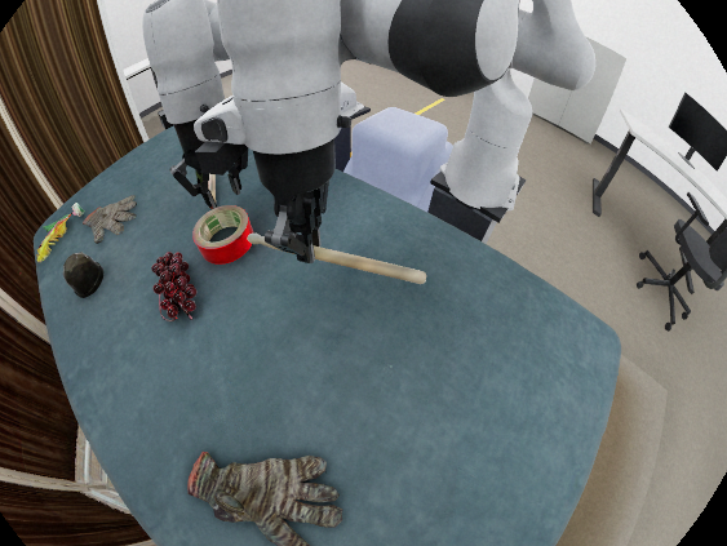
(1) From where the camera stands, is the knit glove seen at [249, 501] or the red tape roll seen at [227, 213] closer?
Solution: The knit glove
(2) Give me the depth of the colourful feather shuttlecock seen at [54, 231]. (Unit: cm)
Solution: 46.7 cm
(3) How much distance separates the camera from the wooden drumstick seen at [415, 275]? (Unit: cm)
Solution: 34.9 cm
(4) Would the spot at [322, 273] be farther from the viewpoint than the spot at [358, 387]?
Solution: Yes
